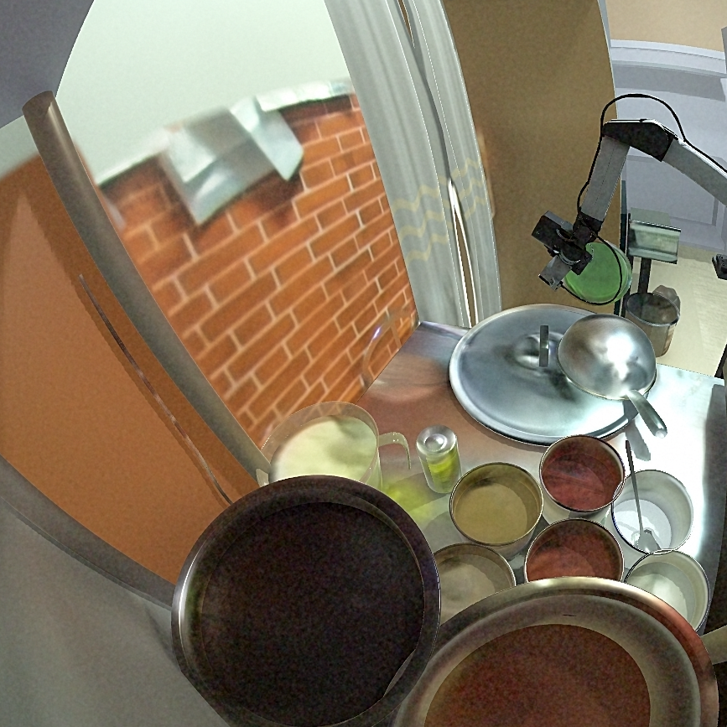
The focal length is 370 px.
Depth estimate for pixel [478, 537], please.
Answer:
As far as I can tell, pixel [478, 537] is 16 in from the camera.
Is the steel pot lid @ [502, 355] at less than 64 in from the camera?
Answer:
yes
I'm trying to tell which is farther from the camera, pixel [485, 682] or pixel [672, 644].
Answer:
Between pixel [485, 682] and pixel [672, 644], the object deeper in the scene is pixel [485, 682].
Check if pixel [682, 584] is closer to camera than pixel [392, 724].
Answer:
no
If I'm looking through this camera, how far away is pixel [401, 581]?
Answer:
Seen from the camera, pixel [401, 581] lies at a depth of 13 in.
